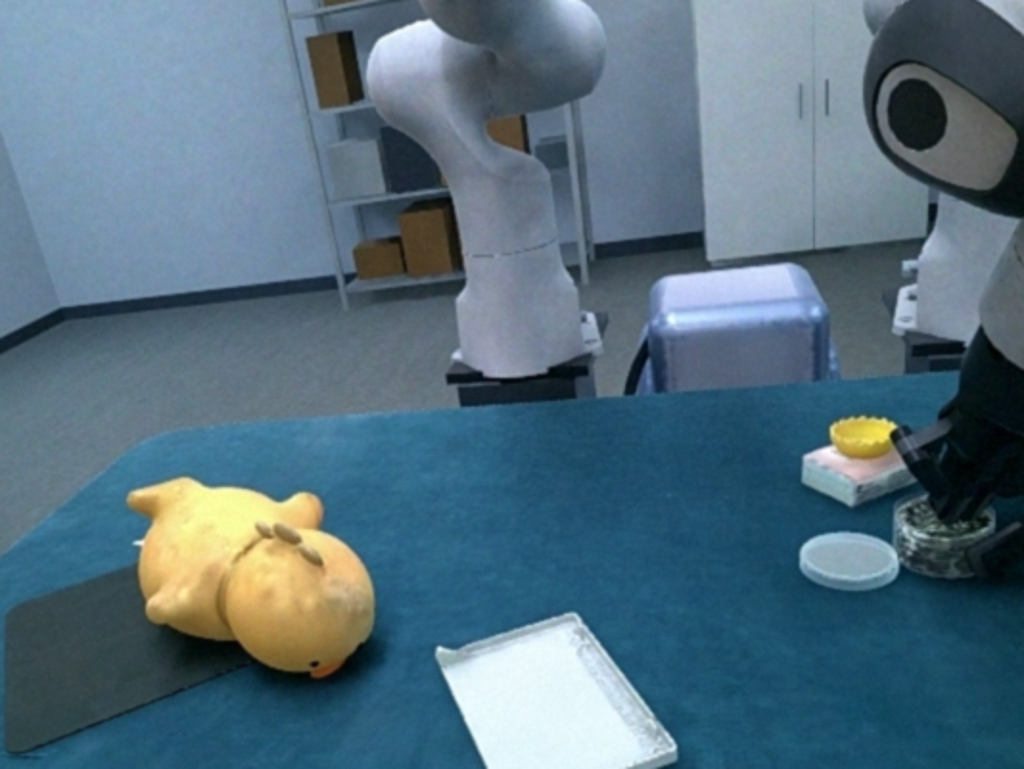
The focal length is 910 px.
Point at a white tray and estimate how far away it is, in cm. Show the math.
Position in the image: (564, 714)
Opposite edges: (472, 735), (627, 678)
Size in pixels = √((627 - 472)² + (735 - 678)²) = 165 px
True size ≈ 9.8 cm
Distance from the camera = focal length · true size / size in pixels = 910 · 9.8 / 165 = 54.0 cm
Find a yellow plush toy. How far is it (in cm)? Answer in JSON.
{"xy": [185, 566], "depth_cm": 61.1}
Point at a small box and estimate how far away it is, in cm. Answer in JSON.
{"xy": [827, 472], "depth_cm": 69.6}
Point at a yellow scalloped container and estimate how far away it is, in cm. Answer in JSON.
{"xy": [869, 445], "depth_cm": 67.7}
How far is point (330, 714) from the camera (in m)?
0.566
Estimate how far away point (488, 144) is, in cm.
97.4
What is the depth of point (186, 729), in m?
0.576
